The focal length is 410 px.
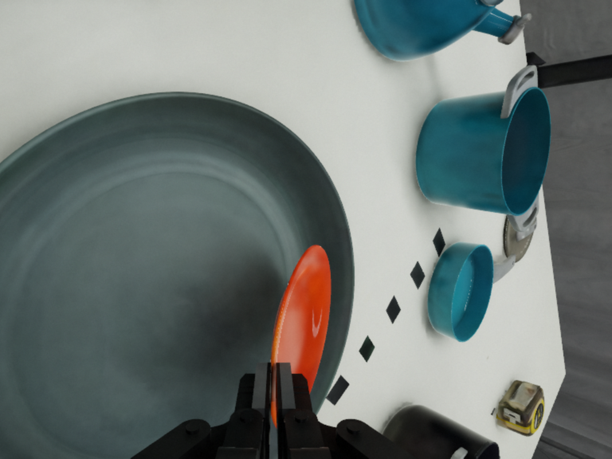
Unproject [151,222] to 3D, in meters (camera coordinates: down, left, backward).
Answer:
(-0.004, 0.085, -0.215)

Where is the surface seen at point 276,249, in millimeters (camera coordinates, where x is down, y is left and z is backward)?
(14, 22, -284)

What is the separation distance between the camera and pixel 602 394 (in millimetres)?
1619

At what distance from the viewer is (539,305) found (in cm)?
75.9

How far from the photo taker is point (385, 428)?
0.435 meters

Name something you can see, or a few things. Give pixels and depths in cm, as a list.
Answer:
- teal pot (501, 141): 34.0 cm
- teal frying pan (461, 294): 51.8 cm

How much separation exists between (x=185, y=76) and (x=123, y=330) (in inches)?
5.70

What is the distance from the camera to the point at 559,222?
1219 mm

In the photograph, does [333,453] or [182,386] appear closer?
[333,453]

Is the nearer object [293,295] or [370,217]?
[293,295]

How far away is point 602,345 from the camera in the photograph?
4.872 feet

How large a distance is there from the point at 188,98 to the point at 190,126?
0.030 meters

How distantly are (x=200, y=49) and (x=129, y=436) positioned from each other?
225 mm

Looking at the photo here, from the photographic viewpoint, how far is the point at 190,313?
0.793 ft

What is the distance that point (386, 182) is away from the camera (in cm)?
37.5

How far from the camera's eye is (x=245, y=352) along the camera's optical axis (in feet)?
0.911

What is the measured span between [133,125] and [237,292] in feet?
0.409

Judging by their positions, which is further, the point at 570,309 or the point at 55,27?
the point at 570,309
